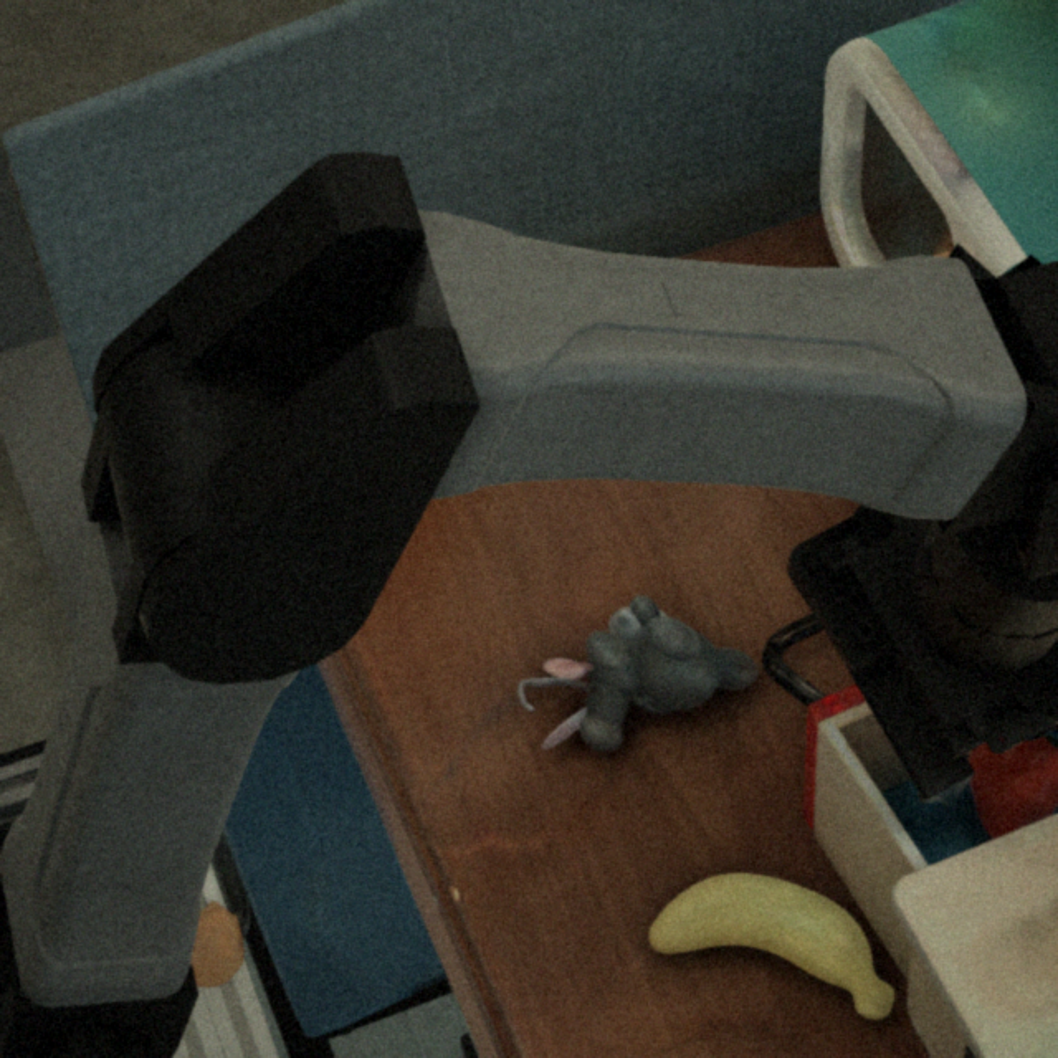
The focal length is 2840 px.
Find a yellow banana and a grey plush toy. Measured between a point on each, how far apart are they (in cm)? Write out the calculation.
Yellow banana: pixel (792, 918), depth ≈ 110.2 cm
Grey plush toy: pixel (685, 668), depth ≈ 116.6 cm
Offset across the image ≈ 10.1 cm
Depth offset = 116.6 - 110.2 = 6.4 cm
Distance = sqrt(offset across the image^2 + depth offset^2) = sqrt(10.1^2 + 6.4^2) = 12.0 cm
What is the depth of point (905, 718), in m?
1.013
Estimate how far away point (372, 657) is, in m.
1.215
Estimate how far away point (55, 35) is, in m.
2.394
